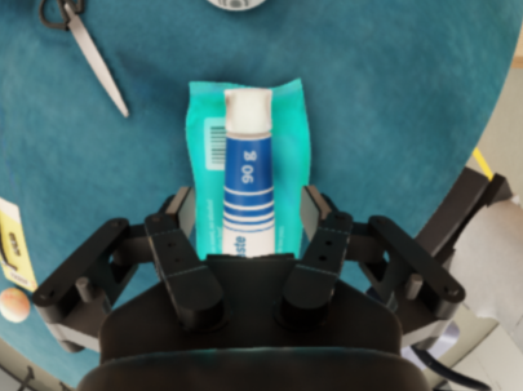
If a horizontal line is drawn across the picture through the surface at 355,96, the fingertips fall below it.
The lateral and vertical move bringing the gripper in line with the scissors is 140 mm to the left and 99 mm up.
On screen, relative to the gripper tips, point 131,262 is lower.
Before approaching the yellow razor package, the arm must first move 340 mm to the left and 111 mm down.
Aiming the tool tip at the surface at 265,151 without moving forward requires 11 mm to the right and 26 mm up.
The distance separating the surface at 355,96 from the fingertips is 145 mm.
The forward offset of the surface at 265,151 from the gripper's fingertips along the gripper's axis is 20 mm.
